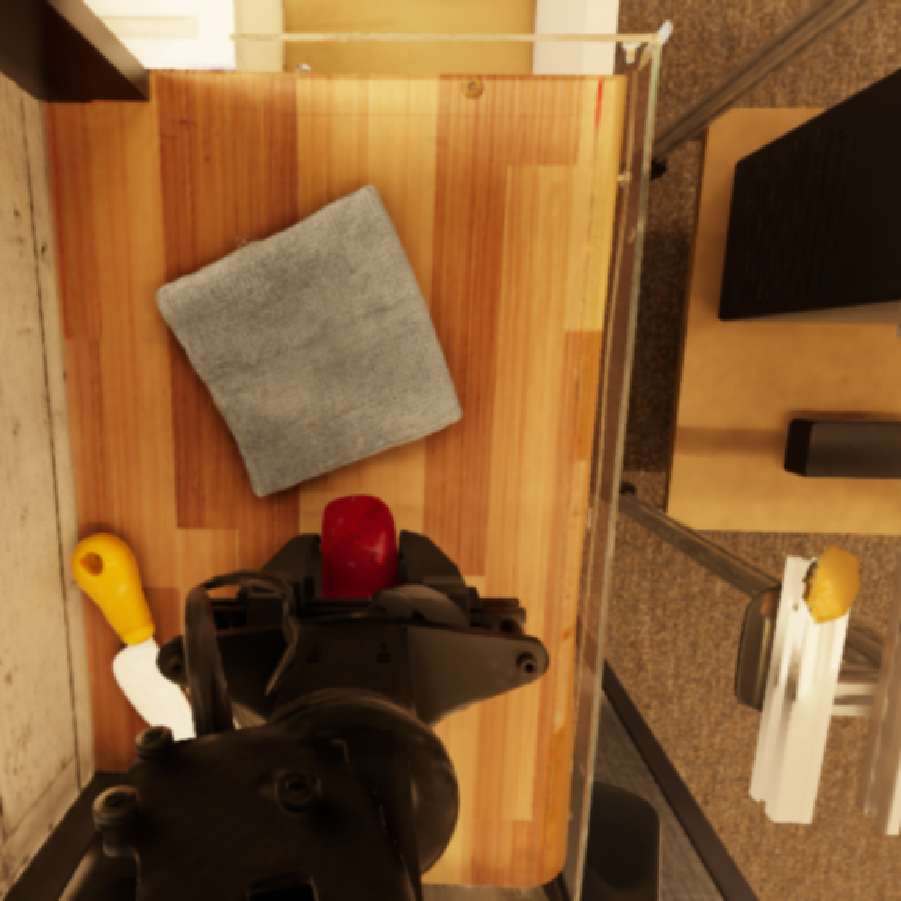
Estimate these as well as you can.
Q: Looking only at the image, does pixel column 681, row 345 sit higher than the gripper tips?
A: Yes.
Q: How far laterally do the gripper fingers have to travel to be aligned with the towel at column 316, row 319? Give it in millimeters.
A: Maybe 20 mm to the left.
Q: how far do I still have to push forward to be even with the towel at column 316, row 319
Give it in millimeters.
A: 46 mm.
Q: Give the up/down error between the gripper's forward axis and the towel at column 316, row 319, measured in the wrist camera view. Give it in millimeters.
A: The towel at column 316, row 319 is 96 mm up.
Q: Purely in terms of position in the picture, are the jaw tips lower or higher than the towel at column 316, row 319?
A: The jaw tips are lower in the picture.
